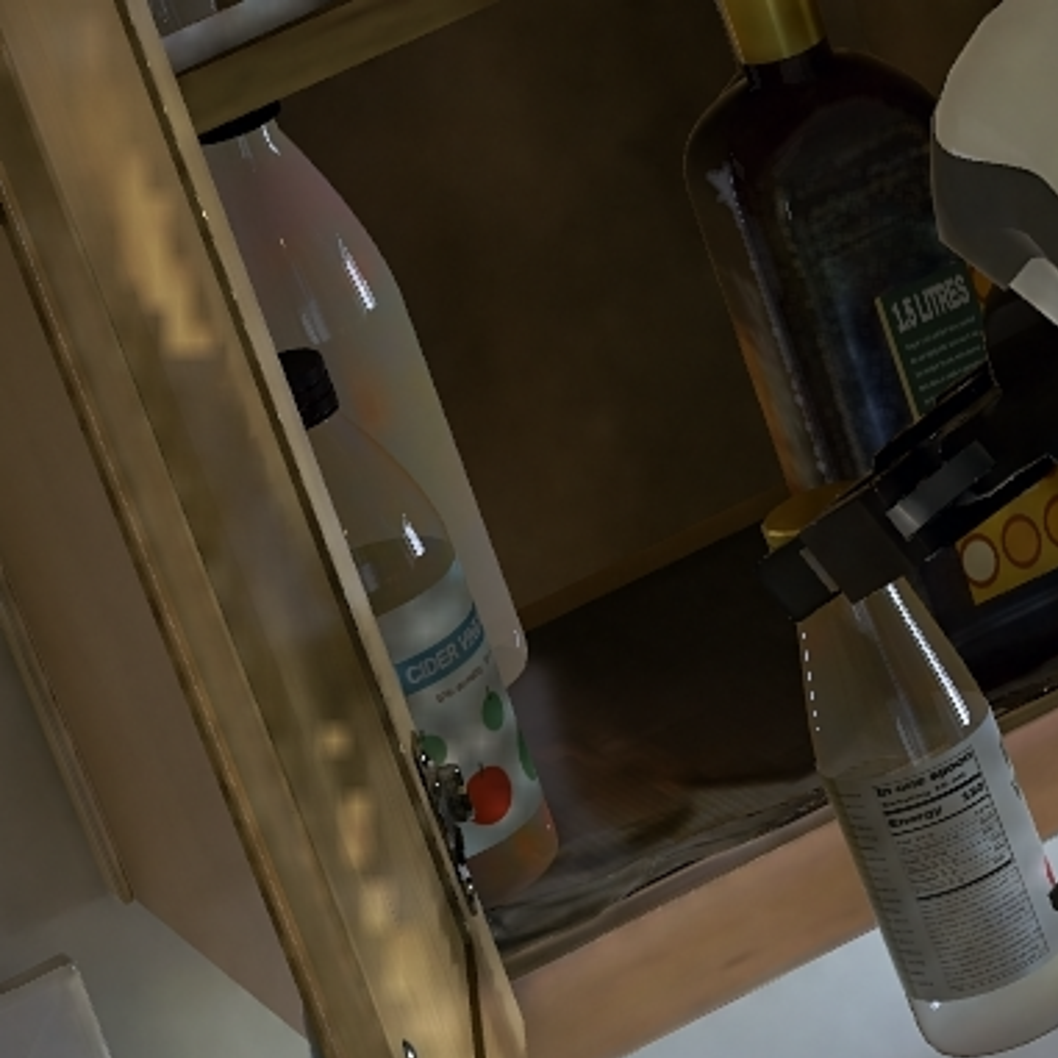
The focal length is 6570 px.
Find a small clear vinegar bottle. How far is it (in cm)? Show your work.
Location: (901, 770)
Edge pixels: (850, 850), (1018, 787)
Size in the image = sqrt((1018 - 850)^2 + (850 - 787)^2) = 179 px
Physical size ≈ 5.4 cm
Depth = focal length * physical size / size in the image = 6570 * 5.4 / 179 = 198.2 cm
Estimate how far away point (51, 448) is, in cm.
212.2
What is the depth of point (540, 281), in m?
2.328
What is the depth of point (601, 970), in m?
2.076
